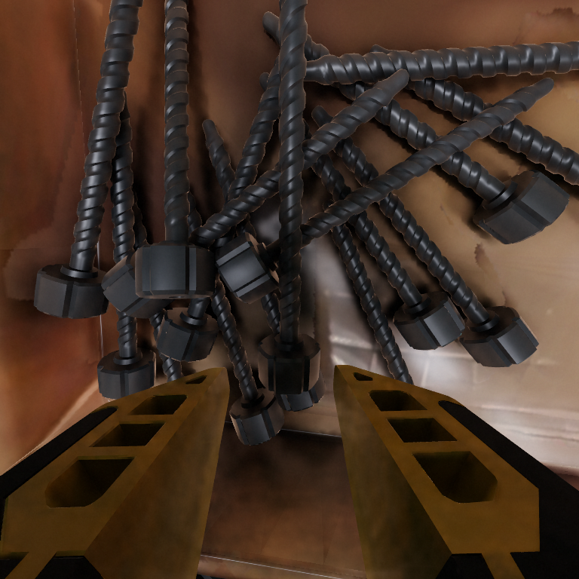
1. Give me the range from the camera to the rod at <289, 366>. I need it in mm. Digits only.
92
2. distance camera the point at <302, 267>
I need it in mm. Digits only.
126
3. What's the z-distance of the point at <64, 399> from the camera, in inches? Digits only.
4.9
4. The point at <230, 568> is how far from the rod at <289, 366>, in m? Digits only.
0.078
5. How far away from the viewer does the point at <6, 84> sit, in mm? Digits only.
88
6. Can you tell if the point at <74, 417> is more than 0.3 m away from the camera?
No
